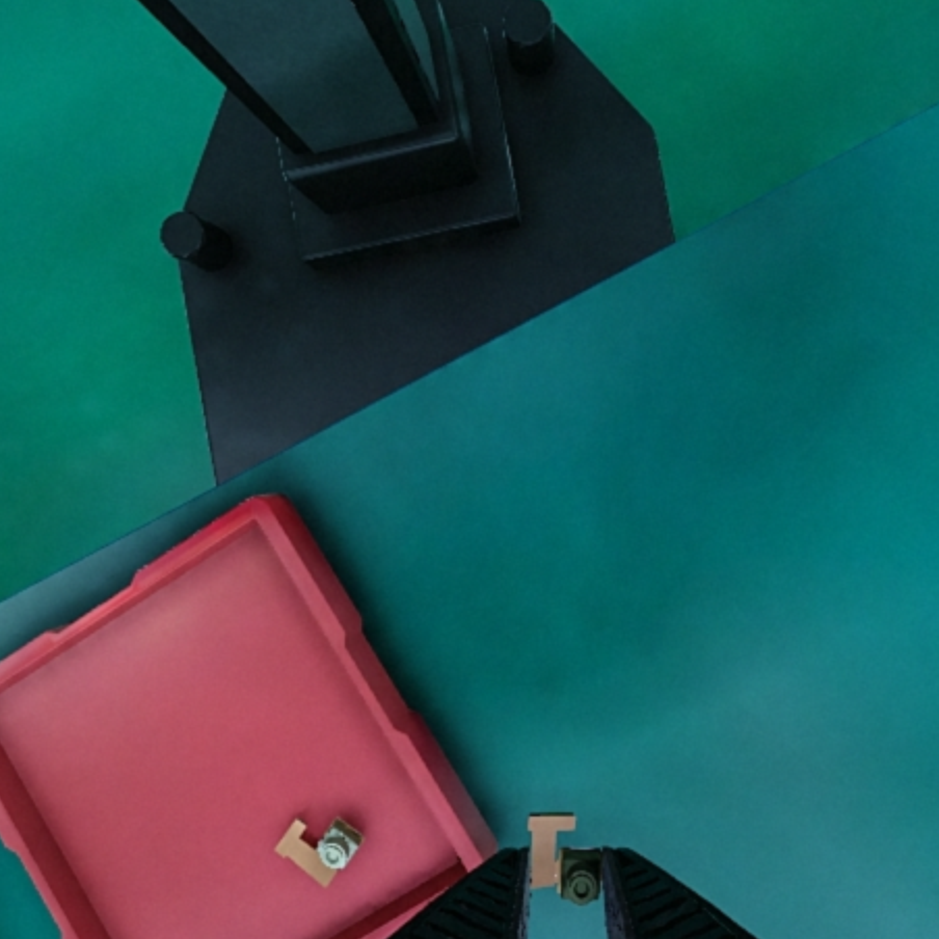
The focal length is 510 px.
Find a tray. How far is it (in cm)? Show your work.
Location: (142, 852)
Edge pixels: (38, 891), (390, 677)
Span in the image = √((390 − 38)² + (891 − 677)²) = 412 px
Actual span ≈ 9.8 cm
Depth = focal length × actual span / span in the image = 510 × 9.8 / 412 = 12.1 cm
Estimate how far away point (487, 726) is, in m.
0.124
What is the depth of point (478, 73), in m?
0.555
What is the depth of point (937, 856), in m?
0.117
